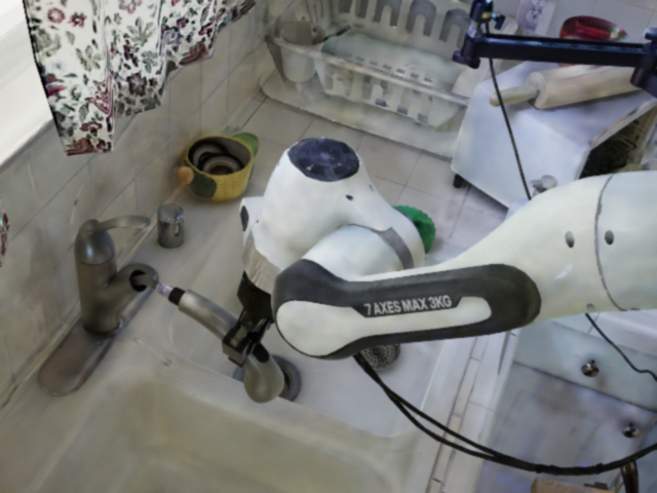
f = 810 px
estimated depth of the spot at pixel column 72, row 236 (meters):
1.1
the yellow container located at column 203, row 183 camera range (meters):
1.4
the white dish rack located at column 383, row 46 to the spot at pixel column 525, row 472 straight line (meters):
1.0
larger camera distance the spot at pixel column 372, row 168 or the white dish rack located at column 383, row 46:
white dish rack located at column 383, row 46
